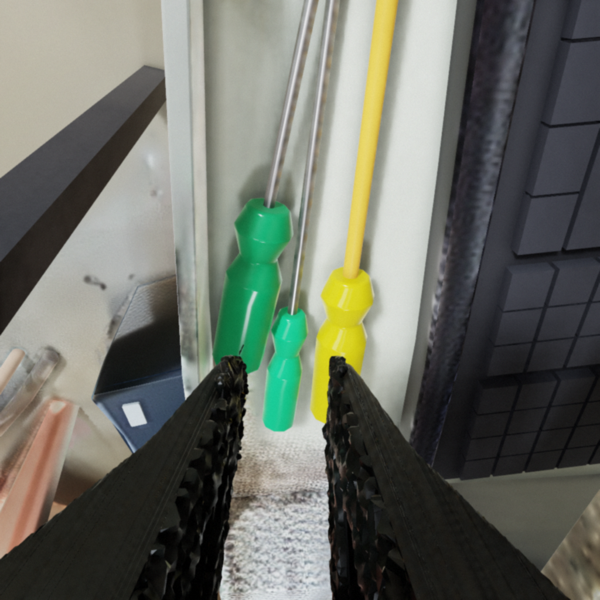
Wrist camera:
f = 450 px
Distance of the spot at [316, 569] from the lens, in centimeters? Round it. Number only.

25

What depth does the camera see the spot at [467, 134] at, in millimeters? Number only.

145

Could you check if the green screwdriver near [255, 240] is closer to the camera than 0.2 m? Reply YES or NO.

YES

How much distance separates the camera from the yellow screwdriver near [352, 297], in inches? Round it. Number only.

7

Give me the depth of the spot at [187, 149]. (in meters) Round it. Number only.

0.12

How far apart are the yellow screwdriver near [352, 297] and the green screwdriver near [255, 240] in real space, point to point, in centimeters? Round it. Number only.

5

